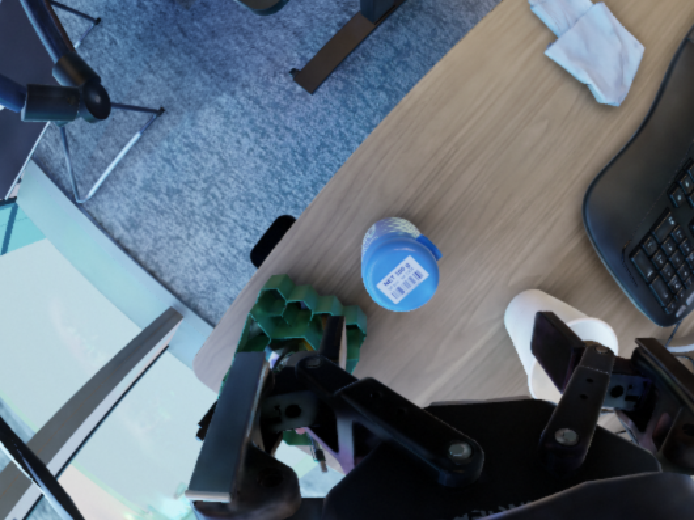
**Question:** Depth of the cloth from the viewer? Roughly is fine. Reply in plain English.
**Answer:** The cloth has a depth from the camera of 27 centimetres.

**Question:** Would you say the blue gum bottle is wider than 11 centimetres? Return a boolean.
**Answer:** False

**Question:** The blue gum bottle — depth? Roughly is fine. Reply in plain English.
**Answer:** The blue gum bottle lies at roughly 25 centimetres from the camera.

